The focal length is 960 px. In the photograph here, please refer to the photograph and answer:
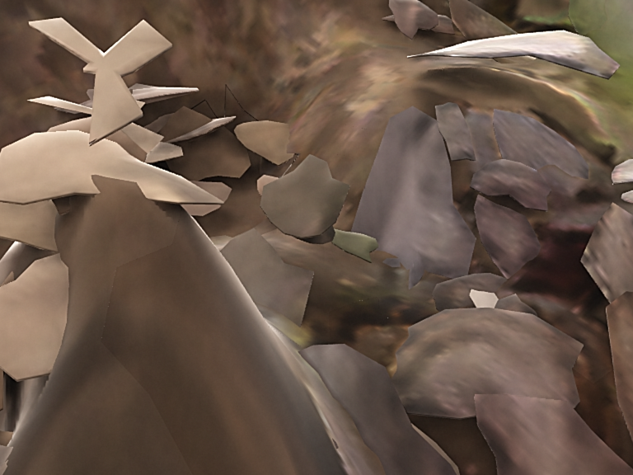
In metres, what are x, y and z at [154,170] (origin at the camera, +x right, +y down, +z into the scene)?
(-0.021, -0.009, 0.127)

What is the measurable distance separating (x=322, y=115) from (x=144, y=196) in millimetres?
150

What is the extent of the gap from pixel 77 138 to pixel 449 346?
0.090 m

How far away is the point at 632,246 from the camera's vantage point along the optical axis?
0.207 meters

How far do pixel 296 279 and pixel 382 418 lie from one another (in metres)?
0.037

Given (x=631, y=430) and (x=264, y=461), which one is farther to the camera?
(x=631, y=430)

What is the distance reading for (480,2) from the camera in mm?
304

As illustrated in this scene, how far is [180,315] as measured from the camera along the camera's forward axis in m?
0.109

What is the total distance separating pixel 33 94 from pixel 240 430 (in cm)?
16.9

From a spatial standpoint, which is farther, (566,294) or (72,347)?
(566,294)

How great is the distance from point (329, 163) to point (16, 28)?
0.092 metres

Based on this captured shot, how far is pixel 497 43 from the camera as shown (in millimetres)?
256

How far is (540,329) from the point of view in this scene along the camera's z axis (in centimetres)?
19.2

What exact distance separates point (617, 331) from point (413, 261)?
0.185 feet

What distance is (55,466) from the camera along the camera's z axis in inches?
3.67

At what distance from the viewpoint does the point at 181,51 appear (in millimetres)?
282

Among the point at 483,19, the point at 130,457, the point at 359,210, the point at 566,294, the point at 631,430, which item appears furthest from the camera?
the point at 483,19

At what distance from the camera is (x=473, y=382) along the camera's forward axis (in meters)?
0.179

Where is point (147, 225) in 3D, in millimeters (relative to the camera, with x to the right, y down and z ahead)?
(-20, -1, 115)

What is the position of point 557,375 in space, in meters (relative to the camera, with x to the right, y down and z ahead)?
(0.045, 0.026, 0.183)

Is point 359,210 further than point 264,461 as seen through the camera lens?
Yes

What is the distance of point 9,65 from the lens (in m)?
0.253

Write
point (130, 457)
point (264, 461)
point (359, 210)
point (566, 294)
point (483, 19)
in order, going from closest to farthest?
point (130, 457), point (264, 461), point (566, 294), point (359, 210), point (483, 19)
